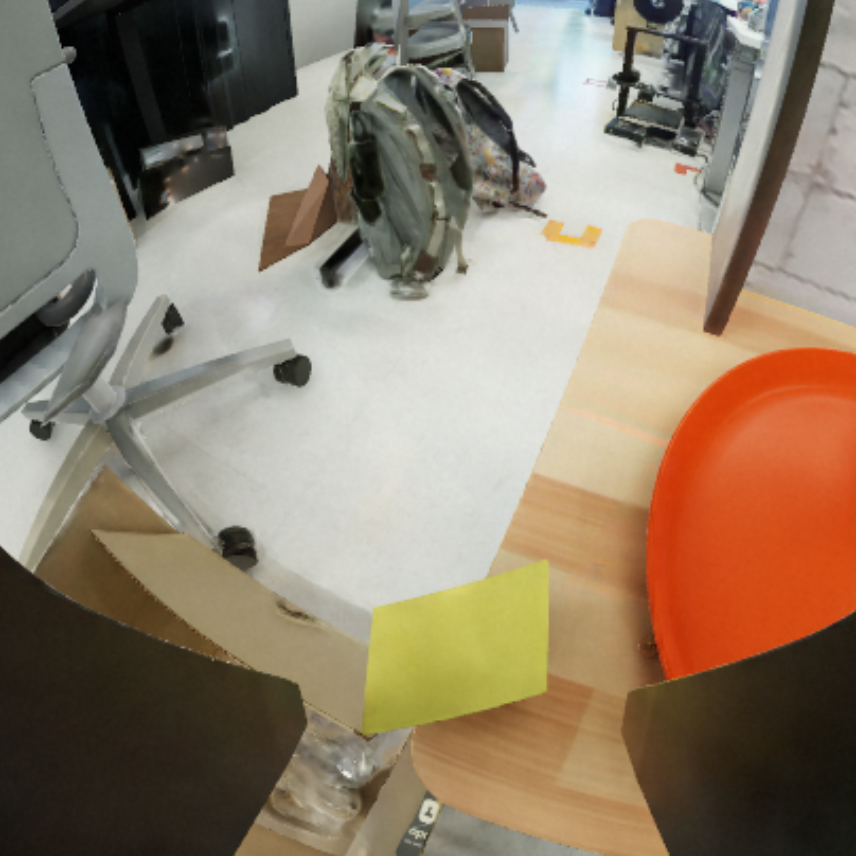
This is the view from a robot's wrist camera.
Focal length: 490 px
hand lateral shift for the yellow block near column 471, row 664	right 0.2cm
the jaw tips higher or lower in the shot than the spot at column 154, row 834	higher
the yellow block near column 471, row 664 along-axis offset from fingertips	0.8cm
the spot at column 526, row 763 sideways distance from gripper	right 1.5cm
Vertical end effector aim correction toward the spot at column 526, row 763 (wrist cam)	down
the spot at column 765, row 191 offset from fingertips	right 10.6cm / up 13.0cm / forward 7.8cm
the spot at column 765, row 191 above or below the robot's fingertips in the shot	above
